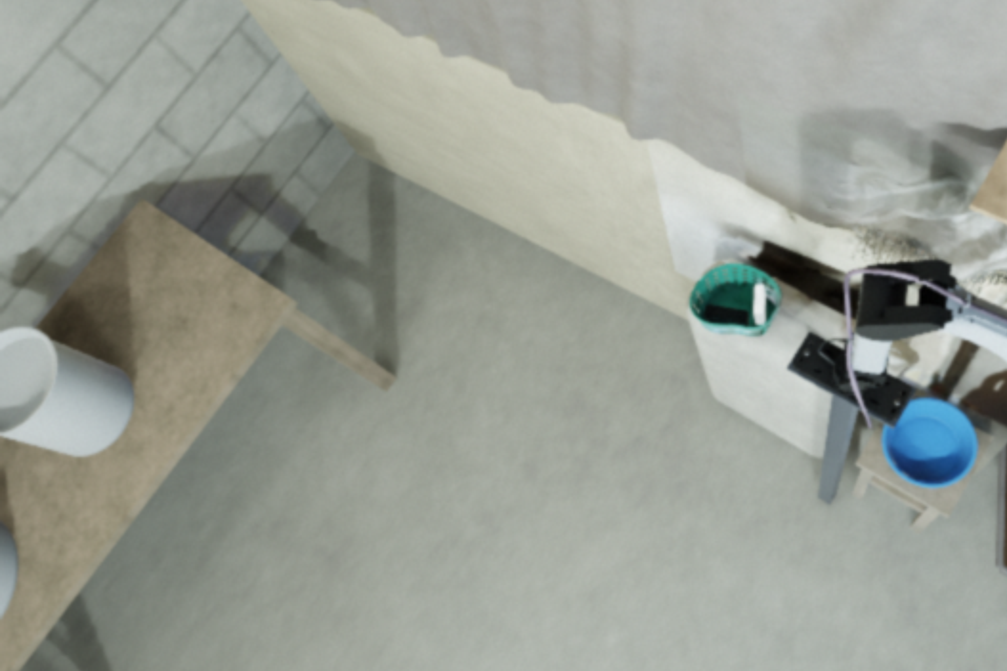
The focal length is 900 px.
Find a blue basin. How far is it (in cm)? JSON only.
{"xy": [921, 459], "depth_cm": 225.0}
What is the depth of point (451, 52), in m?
2.091
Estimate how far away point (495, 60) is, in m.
2.050
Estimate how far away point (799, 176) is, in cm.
169.0
